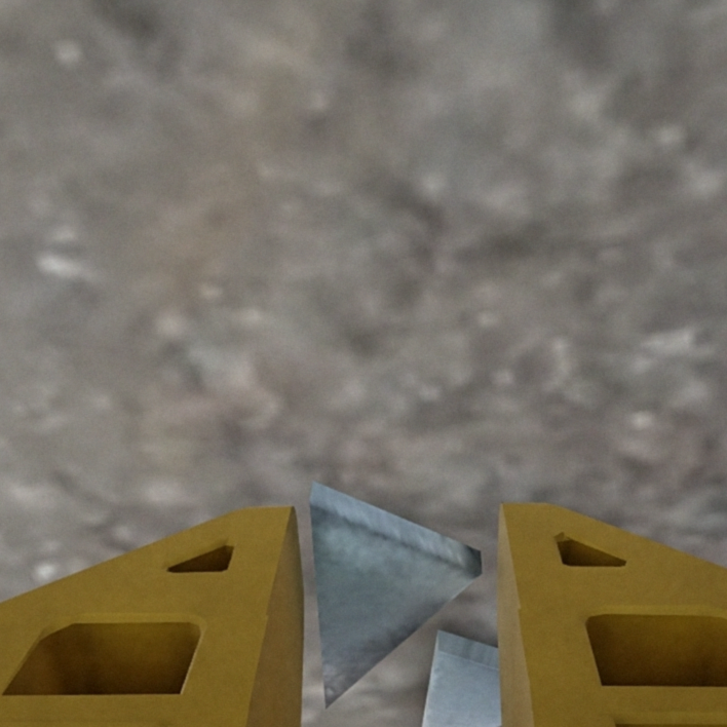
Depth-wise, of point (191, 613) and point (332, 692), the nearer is point (191, 613).
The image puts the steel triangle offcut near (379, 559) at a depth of 0.09 m.
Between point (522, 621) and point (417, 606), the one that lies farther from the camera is point (417, 606).
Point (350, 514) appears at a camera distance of 0.09 m.
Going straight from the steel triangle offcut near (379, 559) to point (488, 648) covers 0.05 m.
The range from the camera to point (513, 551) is 0.08 m.
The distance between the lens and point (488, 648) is 0.14 m.
